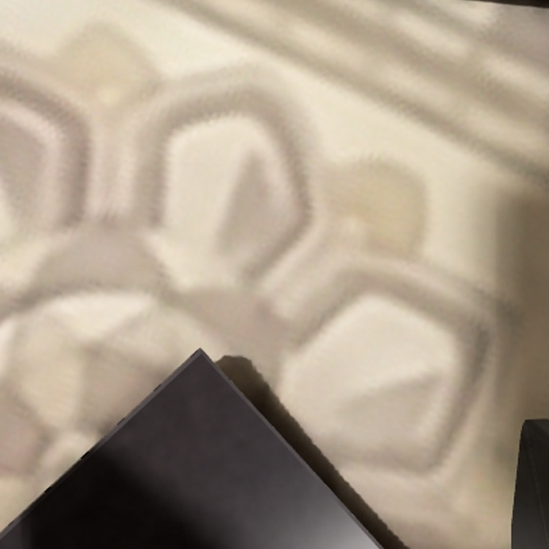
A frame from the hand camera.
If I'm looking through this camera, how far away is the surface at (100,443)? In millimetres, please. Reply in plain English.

Roughly 148 millimetres from the viewpoint.

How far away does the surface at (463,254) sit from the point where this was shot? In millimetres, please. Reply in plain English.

The depth is 173 millimetres.

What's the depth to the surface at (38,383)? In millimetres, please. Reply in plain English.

About 168 millimetres from the camera.

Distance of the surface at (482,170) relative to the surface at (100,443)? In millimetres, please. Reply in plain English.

Just about 70 millimetres.

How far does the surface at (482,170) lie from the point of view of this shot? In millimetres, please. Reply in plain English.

Around 175 millimetres.

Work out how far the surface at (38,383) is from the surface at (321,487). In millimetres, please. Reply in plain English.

They're about 44 millimetres apart.

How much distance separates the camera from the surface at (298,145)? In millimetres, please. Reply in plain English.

It's 176 millimetres away.

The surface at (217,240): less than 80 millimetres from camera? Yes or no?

no

